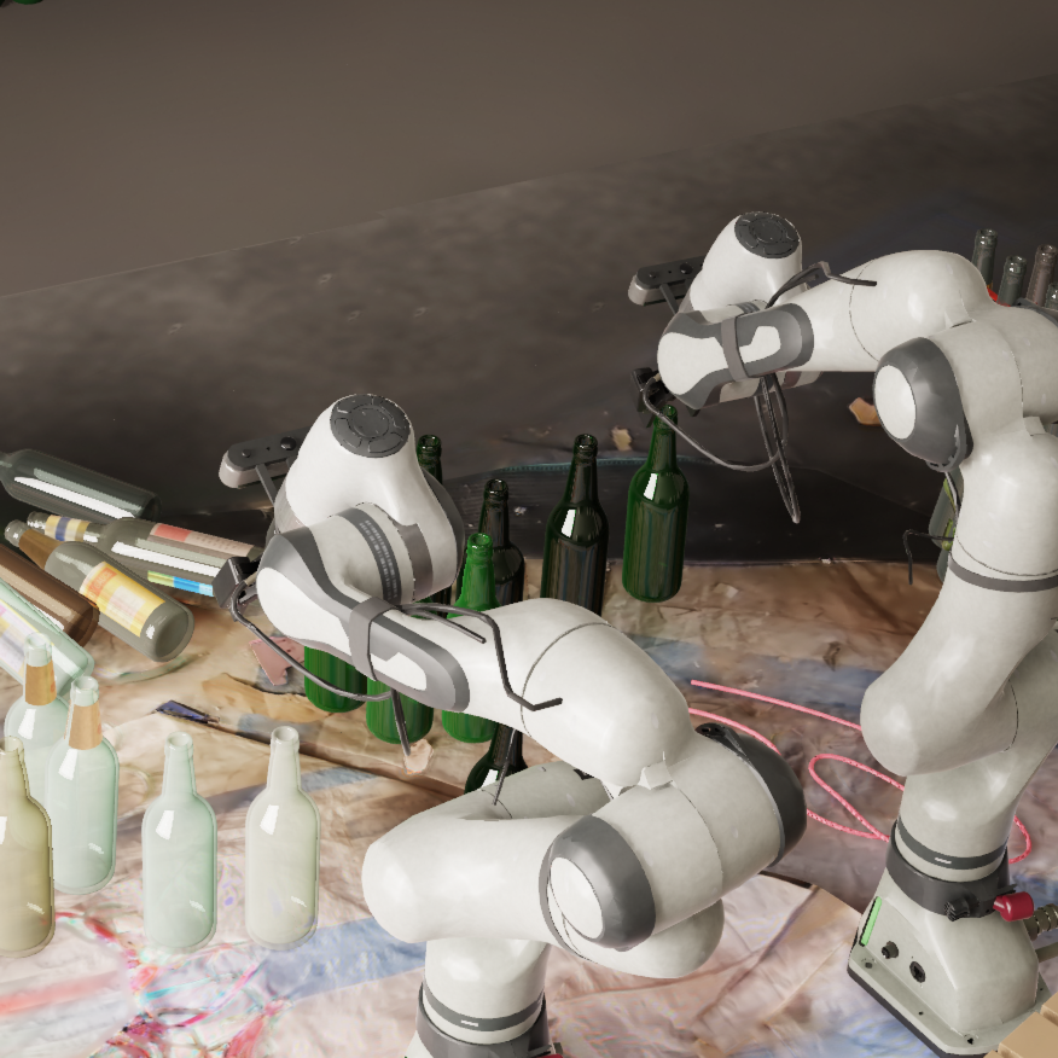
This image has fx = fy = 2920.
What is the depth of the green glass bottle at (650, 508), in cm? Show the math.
True span: about 7.1 cm
Edges: (626, 507), (688, 512)
Apparent span = sqrt((688 - 626)^2 + (512 - 507)^2) = 62 px
Depth = focal length * true span / apparent span = 2920 * 7.1 / 62 = 334.4 cm
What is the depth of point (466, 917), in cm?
248.6
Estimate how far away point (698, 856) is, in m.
2.238
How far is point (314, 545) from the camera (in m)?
2.440
